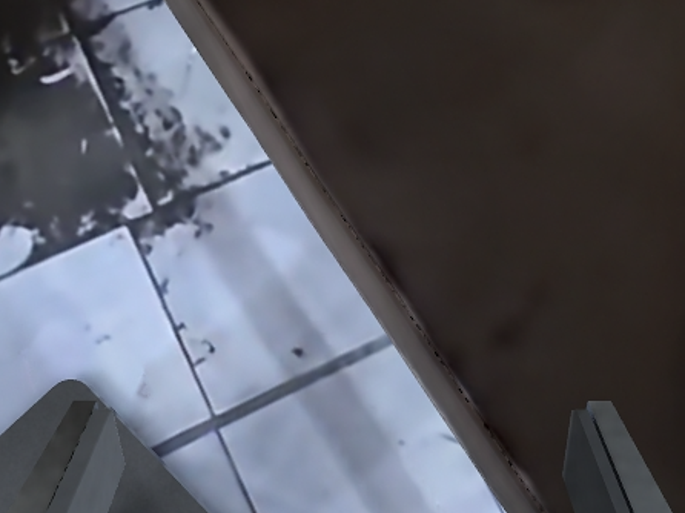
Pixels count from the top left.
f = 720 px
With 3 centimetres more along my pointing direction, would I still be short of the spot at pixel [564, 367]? Yes.
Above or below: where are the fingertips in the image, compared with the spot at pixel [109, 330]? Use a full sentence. In the image, the fingertips are below the spot at pixel [109, 330].
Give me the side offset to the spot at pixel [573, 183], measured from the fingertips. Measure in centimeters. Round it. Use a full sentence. Measured left/right from the fingertips, the spot at pixel [573, 183] sits 7 centimetres right.
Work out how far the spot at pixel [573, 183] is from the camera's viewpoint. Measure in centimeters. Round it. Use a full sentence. Measured from the camera, the spot at pixel [573, 183] is 23 centimetres away.
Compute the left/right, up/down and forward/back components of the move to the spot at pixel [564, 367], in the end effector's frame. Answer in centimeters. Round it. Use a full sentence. In the gripper's own frame, the offset from the fingertips to the spot at pixel [564, 367] is 7 centimetres right, 5 centimetres down and 8 centimetres forward.
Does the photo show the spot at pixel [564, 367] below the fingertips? No.
